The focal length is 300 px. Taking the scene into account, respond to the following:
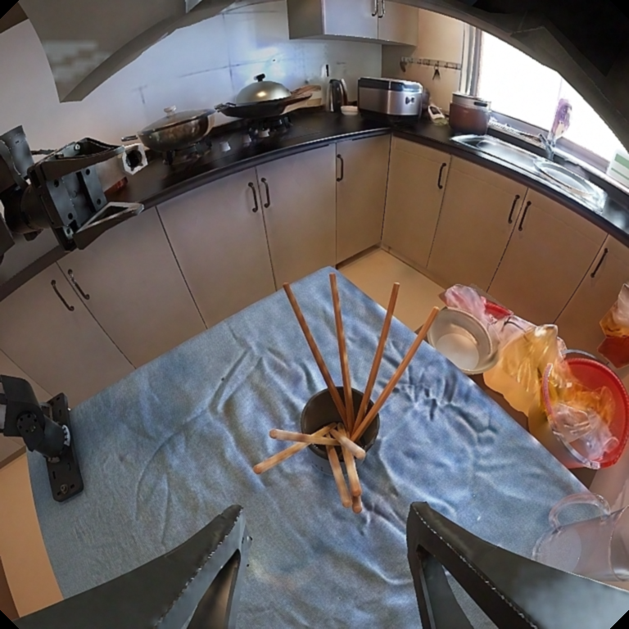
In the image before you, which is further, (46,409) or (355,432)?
(46,409)

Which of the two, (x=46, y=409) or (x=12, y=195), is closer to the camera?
(x=12, y=195)

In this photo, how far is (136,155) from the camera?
0.904ft

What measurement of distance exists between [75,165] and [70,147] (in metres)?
0.041

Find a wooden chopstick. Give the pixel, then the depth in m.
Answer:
(390, 384), 0.268 m

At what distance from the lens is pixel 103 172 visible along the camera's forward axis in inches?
9.78

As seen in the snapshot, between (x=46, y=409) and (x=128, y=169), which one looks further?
(x=46, y=409)

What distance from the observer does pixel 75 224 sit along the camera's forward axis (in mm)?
232

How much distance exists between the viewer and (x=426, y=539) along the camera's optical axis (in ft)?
0.192

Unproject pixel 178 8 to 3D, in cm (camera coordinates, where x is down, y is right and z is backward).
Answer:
(-2.3, -1.0, -1.2)

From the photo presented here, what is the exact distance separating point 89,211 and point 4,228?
0.350ft

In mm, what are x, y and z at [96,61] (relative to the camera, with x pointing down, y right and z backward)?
(-14, -12, -9)

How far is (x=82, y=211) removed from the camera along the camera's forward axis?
226 mm

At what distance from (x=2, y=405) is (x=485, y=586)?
48.3cm

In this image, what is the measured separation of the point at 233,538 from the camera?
60mm

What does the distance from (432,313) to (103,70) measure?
250 millimetres

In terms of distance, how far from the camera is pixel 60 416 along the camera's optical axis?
0.369 meters

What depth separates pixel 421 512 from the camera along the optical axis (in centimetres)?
6.7
